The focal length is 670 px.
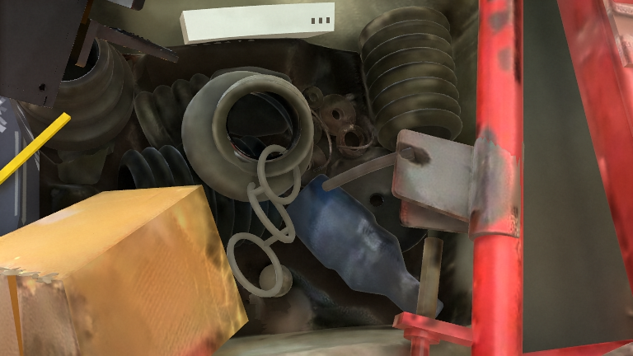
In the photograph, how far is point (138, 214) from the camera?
0.479 m

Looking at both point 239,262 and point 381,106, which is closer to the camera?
point 239,262

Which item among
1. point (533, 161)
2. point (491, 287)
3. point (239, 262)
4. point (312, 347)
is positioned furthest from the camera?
point (533, 161)

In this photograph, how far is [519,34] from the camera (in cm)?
55.1

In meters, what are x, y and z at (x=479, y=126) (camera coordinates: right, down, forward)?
(0.130, -0.041, 0.535)

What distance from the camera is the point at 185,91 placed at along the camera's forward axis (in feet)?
2.125

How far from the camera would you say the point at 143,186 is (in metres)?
0.560

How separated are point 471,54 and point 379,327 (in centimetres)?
29.6

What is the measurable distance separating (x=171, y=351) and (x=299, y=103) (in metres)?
0.212

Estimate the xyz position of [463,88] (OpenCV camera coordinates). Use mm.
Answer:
(155, -94, 707)

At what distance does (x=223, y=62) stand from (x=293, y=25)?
0.082 m

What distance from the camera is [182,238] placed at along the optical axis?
49.2 centimetres

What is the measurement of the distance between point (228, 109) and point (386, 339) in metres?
0.229

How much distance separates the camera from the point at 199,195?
515 millimetres

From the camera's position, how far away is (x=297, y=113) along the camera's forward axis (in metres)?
0.547

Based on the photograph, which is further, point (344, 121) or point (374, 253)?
point (344, 121)

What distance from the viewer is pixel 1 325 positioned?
1.386 feet
